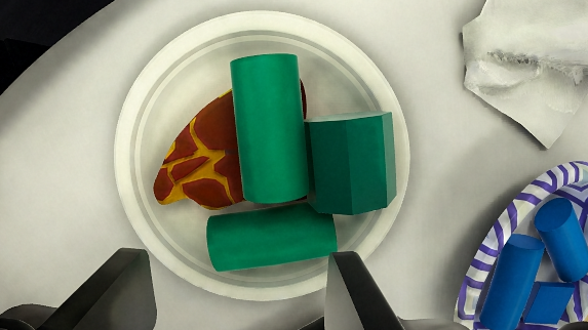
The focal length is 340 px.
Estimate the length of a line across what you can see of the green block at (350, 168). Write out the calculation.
Physical size: about 4.4 cm
Opposite edges: (348, 112), (352, 215)
Size in the image = sqrt((352 - 348)^2 + (215 - 112)^2) = 103 px
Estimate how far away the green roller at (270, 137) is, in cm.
13.5
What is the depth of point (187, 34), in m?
0.158
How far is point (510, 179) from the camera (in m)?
0.175
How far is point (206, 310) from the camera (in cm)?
18.6
